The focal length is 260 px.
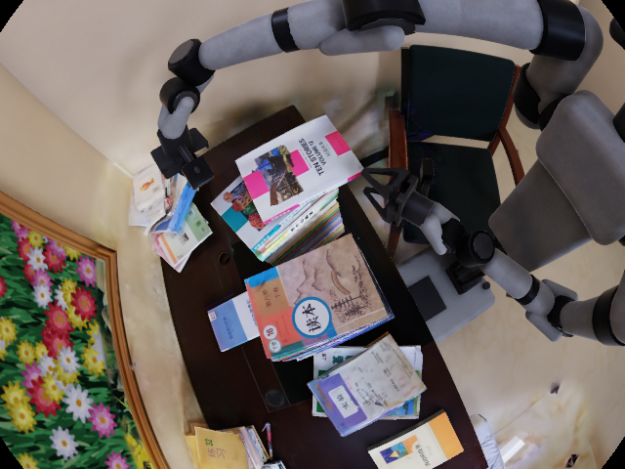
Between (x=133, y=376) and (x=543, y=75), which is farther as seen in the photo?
(x=133, y=376)

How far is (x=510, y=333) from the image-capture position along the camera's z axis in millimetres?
1139

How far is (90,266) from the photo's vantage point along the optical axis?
0.560 meters

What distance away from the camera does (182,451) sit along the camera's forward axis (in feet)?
1.632

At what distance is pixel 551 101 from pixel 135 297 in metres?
1.139

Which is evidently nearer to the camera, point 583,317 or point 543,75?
point 543,75

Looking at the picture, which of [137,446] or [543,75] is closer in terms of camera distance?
[543,75]

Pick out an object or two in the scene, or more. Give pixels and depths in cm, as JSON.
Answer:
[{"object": "language textbook", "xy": [321, 286], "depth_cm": 50.8}]

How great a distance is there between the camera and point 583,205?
0.209 meters

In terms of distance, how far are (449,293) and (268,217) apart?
107.5 centimetres

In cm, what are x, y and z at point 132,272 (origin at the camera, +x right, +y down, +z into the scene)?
(-64.5, 13.5, 75.5)

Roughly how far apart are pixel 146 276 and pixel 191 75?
0.800m

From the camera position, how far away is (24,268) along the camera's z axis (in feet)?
1.060

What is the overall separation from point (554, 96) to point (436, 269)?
3.667 ft

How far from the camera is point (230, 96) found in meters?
0.904

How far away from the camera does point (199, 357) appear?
75.1cm

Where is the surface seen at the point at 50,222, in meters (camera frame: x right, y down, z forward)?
(-0.712, -0.033, 0.434)

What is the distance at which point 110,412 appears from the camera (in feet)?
1.239
